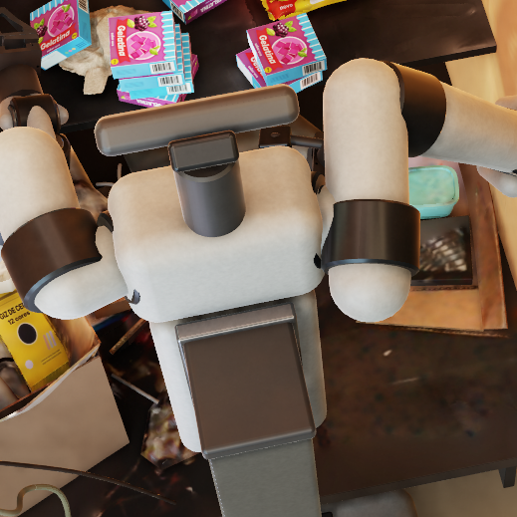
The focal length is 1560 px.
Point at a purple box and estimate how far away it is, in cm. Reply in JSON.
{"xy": [135, 58], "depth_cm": 210.0}
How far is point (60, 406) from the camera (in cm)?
212.1
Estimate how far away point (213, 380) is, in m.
1.509
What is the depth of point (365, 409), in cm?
233.8
